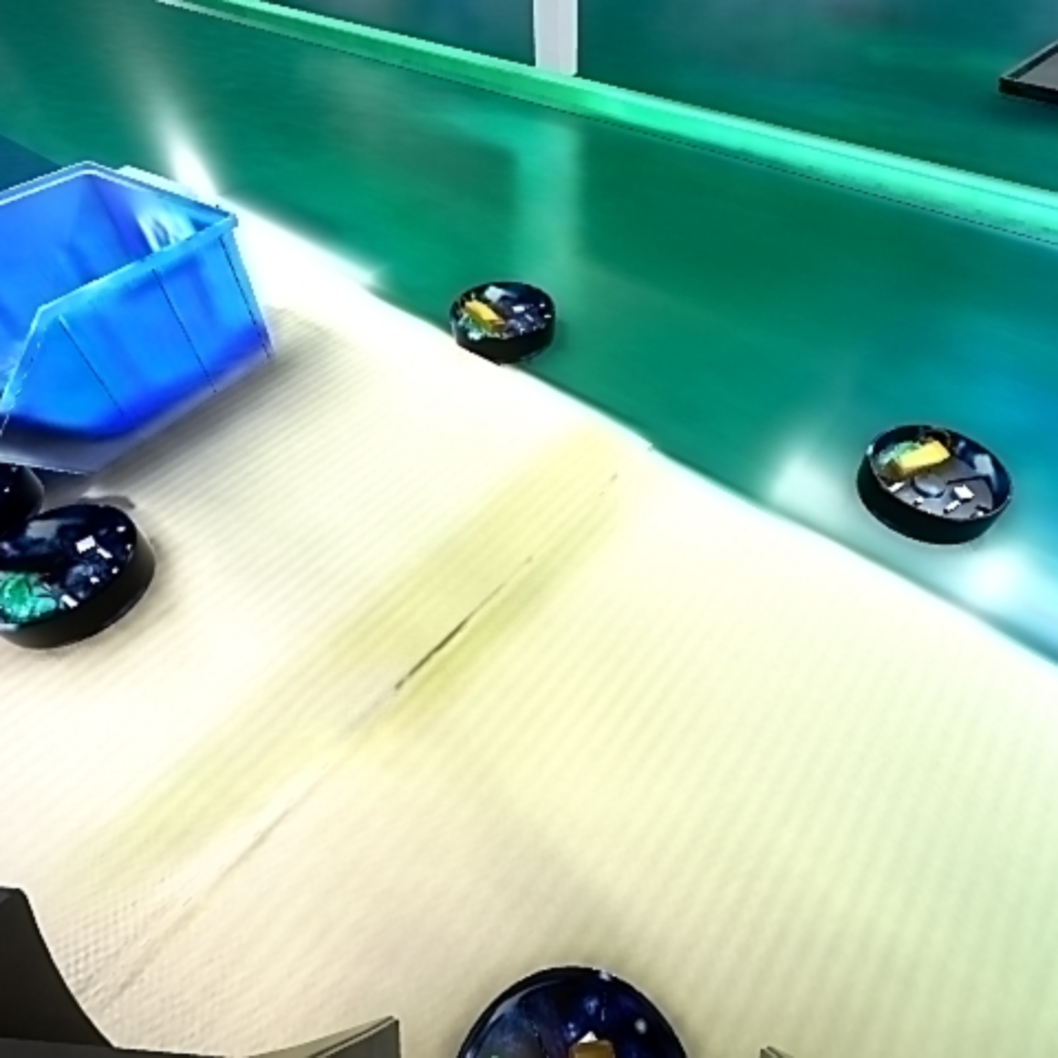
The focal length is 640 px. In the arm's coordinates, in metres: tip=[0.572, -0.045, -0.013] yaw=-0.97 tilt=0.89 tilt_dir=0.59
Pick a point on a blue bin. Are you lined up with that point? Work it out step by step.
Blue bin: at (82, 278)
Spot straight below the gripper: (576, 1052)
Gap right in the picture ≈ -0.280 m
Gap up in the picture ≈ 0.300 m
Picture right, in the arm's axes = (cos(yaw), sin(yaw)) = (cos(-0.97), sin(-0.97)) = (0.565, -0.825)
Picture up, in the arm's axes = (-sin(yaw), cos(yaw)) = (0.825, 0.565)
Move = gap right × picture right + gap up × picture up = -0.280 × (0.565, -0.825) + 0.300 × (0.825, 0.565) = (0.089, 0.400) m
Goal = tip + move = (0.572, -0.045) + (0.089, 0.400) = (0.661, 0.355) m
Length of the move = √(0.089² + 0.400²) = 0.410 m
Lined up (within 0.02 m)? 0.410 ≥ 0.02, so no
